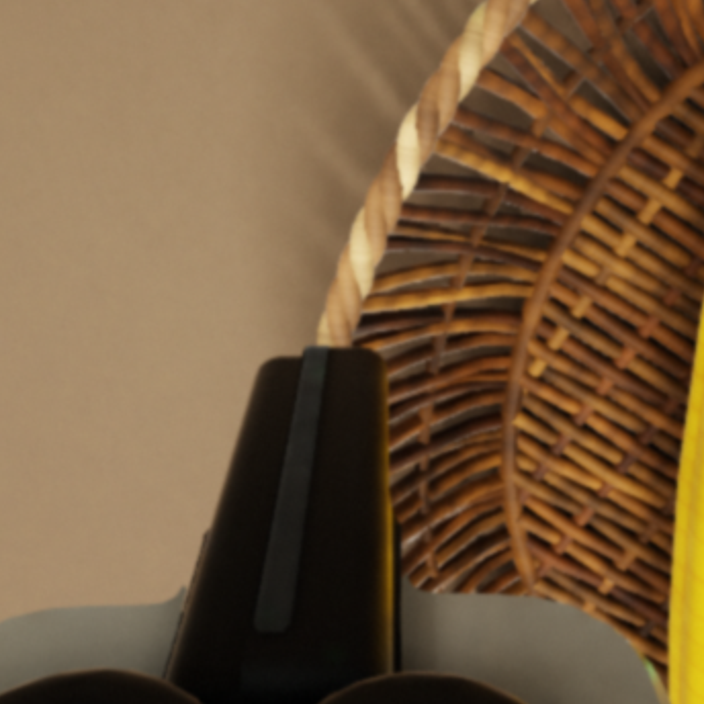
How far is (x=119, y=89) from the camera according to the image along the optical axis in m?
0.18

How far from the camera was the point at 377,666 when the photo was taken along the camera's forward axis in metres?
0.04

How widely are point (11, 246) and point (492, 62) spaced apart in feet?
0.34

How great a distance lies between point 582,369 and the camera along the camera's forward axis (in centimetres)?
18.3

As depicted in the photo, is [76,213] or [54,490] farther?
[54,490]

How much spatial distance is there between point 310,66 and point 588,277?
0.07 m

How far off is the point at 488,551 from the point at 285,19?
0.374 ft

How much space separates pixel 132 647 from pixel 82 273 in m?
0.15

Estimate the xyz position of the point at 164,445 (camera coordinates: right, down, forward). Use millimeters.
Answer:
(-40, 20, 203)

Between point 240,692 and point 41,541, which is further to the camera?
point 41,541

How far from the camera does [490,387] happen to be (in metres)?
0.18

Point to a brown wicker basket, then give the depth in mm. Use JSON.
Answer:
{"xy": [614, 420], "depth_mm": 187}

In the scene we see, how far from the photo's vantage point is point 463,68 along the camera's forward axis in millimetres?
124

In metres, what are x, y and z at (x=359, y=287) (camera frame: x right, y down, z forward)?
(0.001, -0.010, 0.136)

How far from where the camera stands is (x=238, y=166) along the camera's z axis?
181mm

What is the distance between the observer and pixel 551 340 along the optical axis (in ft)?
0.60

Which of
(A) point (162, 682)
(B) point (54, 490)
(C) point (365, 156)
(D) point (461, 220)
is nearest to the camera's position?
(A) point (162, 682)

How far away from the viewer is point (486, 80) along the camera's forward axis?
0.13 m
